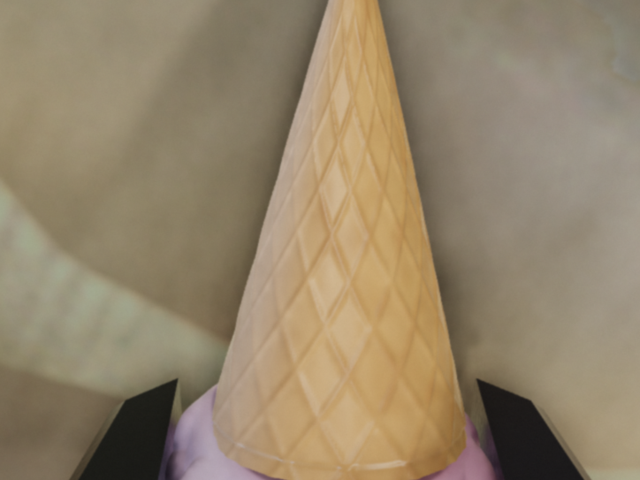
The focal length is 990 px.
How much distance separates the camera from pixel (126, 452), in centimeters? 12.4 cm
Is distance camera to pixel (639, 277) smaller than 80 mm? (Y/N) N
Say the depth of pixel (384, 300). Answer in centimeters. 10.9 cm
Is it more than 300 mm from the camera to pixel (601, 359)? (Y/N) N
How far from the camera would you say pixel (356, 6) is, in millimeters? 109 mm
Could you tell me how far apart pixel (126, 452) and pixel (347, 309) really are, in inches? 1.5 in
